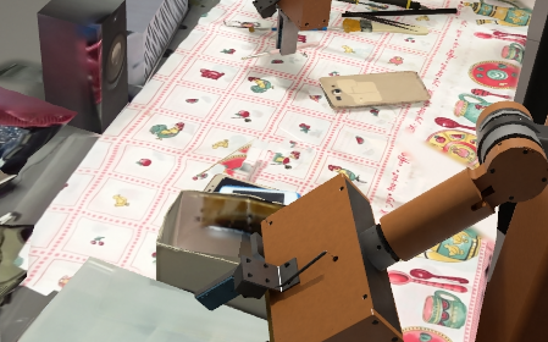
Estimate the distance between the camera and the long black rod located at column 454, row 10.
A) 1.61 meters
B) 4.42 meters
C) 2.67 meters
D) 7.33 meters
A

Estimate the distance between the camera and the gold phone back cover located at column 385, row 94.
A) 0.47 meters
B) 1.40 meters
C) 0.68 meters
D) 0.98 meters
B

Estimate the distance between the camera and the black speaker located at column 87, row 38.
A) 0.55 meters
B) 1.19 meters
B

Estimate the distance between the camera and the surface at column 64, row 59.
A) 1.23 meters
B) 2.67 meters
A

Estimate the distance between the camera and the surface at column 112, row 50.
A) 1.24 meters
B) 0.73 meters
A

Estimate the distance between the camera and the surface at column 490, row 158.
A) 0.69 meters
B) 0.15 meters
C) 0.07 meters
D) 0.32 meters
A

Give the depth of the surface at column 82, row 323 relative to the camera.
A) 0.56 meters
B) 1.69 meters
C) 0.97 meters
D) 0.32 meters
C

